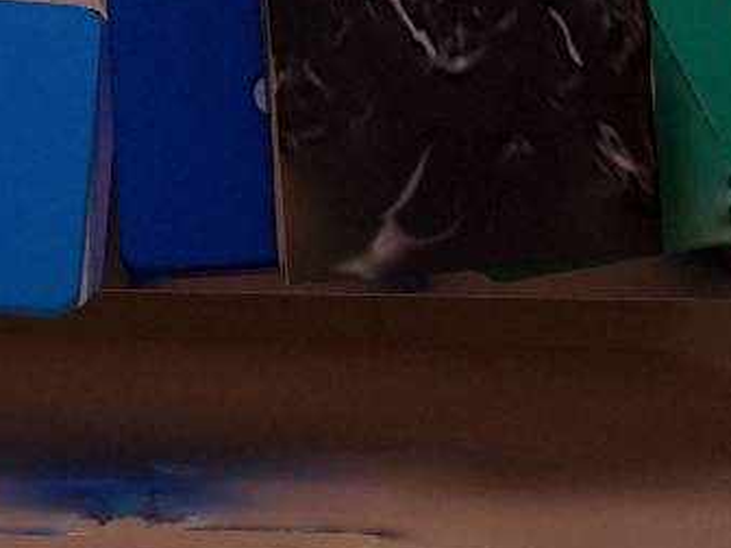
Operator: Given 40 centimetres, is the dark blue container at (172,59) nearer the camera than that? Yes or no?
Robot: no
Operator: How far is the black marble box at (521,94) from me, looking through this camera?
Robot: 52.4 centimetres
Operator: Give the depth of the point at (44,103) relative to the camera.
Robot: 56.4 centimetres
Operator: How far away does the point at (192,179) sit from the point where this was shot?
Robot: 57.3 centimetres
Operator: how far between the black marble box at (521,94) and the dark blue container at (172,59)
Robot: 13.6 centimetres
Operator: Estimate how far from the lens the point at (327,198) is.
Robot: 51.8 centimetres
